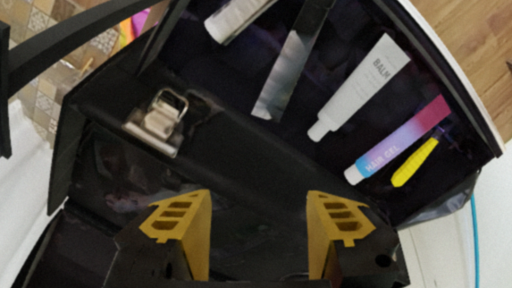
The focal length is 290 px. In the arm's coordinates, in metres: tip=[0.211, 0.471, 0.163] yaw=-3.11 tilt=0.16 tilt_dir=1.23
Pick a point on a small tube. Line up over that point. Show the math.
Small tube: at (236, 21)
Where the gripper would land: (270, 76)
Error right in the picture ≈ -0.031 m
Error up in the picture ≈ 0.063 m
Picture right, in the arm's axes = (cos(yaw), sin(yaw)) = (cos(-3.11), sin(-3.11)) = (-1.000, -0.032)
Picture up, in the arm's axes = (-sin(yaw), cos(yaw)) = (0.032, -1.000)
Move = error right × picture right + error up × picture up = -0.031 × (-1.000, -0.032) + 0.063 × (0.032, -1.000) = (0.033, -0.062) m
New position = tip + move = (0.211, 0.471) + (0.033, -0.062) = (0.244, 0.409) m
Distance to move = √(0.033² + (-0.062)²) = 0.070 m
Lined up before moving (within 0.02 m)? 0.070 ≥ 0.02, so no
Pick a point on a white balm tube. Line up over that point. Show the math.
White balm tube: at (369, 77)
Where the gripper would land: (270, 76)
Error right in the picture ≈ 0.102 m
Error up in the picture ≈ 0.007 m
Picture right, in the arm's axes = (cos(yaw), sin(yaw)) = (cos(-3.11), sin(-3.11)) = (-1.000, -0.032)
Picture up, in the arm's axes = (-sin(yaw), cos(yaw)) = (0.032, -1.000)
Move = error right × picture right + error up × picture up = 0.102 × (-1.000, -0.032) + 0.007 × (0.032, -1.000) = (-0.102, -0.010) m
New position = tip + move = (0.211, 0.471) + (-0.102, -0.010) = (0.109, 0.461) m
Distance to move = √((-0.102)² + (-0.010)²) = 0.102 m
Lined up before moving (within 0.02 m)? 0.102 ≥ 0.02, so no
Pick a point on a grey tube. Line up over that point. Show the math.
Grey tube: at (267, 99)
Where the gripper would land: (270, 76)
Error right in the picture ≈ -0.004 m
Error up in the picture ≈ -0.029 m
Picture right, in the arm's axes = (cos(yaw), sin(yaw)) = (cos(-3.11), sin(-3.11)) = (-1.000, -0.032)
Picture up, in the arm's axes = (-sin(yaw), cos(yaw)) = (0.032, -1.000)
Move = error right × picture right + error up × picture up = -0.004 × (-1.000, -0.032) + (-0.029) × (0.032, -1.000) = (0.003, 0.029) m
New position = tip + move = (0.211, 0.471) + (0.003, 0.029) = (0.214, 0.500) m
Distance to move = √(0.003² + 0.029²) = 0.029 m
Lined up before moving (within 0.02 m)? 0.029 ≥ 0.02, so no
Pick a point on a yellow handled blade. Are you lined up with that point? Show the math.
Yellow handled blade: at (398, 174)
Where the gripper would land: (270, 76)
Error right in the picture ≈ 0.177 m
Error up in the picture ≈ -0.133 m
Picture right, in the arm's axes = (cos(yaw), sin(yaw)) = (cos(-3.11), sin(-3.11)) = (-1.000, -0.032)
Picture up, in the arm's axes = (-sin(yaw), cos(yaw)) = (0.032, -1.000)
Move = error right × picture right + error up × picture up = 0.177 × (-1.000, -0.032) + (-0.133) × (0.032, -1.000) = (-0.181, 0.127) m
New position = tip + move = (0.211, 0.471) + (-0.181, 0.127) = (0.030, 0.598) m
Distance to move = √((-0.181)² + 0.127²) = 0.221 m
Lined up (within 0.02 m)? 0.221 ≥ 0.02, so no
